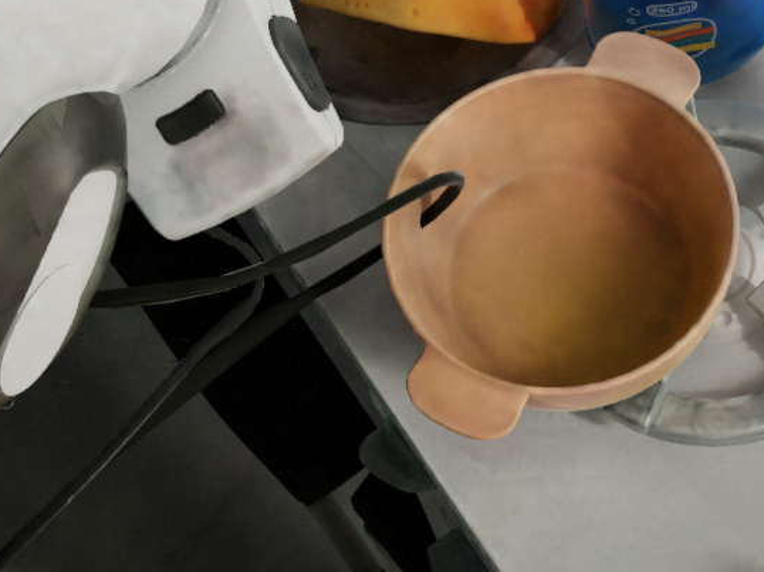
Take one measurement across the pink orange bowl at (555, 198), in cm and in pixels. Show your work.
Real size ~ 12.0 cm
Opposite edges: (389, 286), (732, 181)
Size in pixels = sqrt((732 - 389)**2 + (286 - 181)**2) = 359 px
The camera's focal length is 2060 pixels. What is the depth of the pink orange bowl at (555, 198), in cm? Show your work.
Depth = focal length * real size / size in pixels = 2060 * 12.0 / 359 = 68.9 cm
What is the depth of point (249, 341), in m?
0.718
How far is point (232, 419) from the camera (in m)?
1.210
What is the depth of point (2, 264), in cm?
51.7
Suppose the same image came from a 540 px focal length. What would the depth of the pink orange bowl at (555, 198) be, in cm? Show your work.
Depth = focal length * real size / size in pixels = 540 * 12.0 / 359 = 18.1 cm
